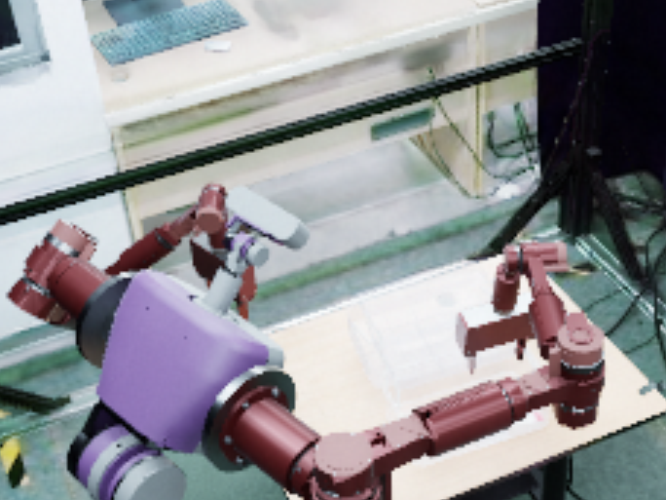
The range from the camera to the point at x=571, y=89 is 12ft.
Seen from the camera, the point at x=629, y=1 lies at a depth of 11ft.
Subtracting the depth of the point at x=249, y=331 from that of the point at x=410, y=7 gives 6ft.
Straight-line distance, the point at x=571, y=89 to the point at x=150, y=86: 4ft.
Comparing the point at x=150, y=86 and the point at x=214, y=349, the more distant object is the point at x=150, y=86.
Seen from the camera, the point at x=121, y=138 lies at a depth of 11ft.
